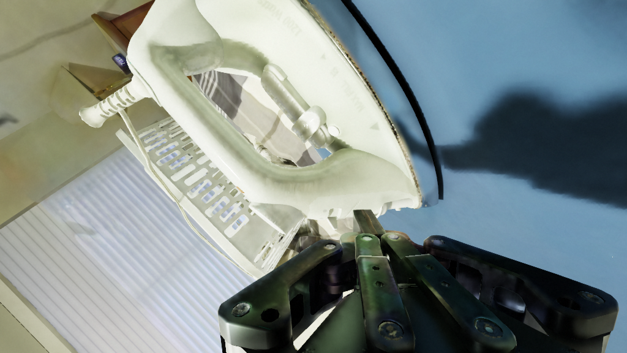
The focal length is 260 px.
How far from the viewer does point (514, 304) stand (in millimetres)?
102

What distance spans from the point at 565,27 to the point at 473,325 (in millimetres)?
119

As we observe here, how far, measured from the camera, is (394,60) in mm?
172

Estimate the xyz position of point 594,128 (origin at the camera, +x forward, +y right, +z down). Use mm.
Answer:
(118, 126, -22)

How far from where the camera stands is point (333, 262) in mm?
115

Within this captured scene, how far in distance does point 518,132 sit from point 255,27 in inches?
6.73

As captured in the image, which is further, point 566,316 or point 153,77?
point 153,77

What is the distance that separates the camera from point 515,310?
10.2 centimetres

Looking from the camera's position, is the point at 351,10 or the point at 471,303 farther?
the point at 351,10

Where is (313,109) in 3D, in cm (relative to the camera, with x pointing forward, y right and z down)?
(18.5, 0.0, -4.7)

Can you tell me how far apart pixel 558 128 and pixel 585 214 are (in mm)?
58

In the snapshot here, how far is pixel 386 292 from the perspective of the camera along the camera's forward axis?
80 mm

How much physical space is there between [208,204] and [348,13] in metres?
0.555

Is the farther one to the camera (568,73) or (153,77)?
(153,77)

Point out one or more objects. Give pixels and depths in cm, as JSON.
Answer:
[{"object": "iron power cord", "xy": [135, 88], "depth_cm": 17.0}, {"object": "white iron", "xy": [369, 128], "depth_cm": 18.0}, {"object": "white laundry basket", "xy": [224, 235], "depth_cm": 59.2}]

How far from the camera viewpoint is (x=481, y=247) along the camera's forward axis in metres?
0.237

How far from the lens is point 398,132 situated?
0.177m

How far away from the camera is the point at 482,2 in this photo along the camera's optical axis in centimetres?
11.8
